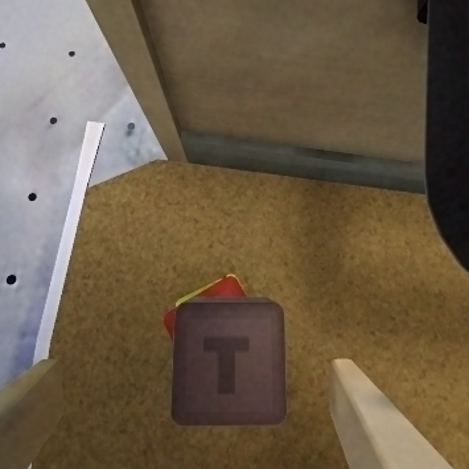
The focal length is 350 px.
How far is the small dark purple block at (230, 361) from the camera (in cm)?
10.3
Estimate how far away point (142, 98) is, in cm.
17.2
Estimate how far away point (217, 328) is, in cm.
10.4
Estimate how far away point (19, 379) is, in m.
0.091
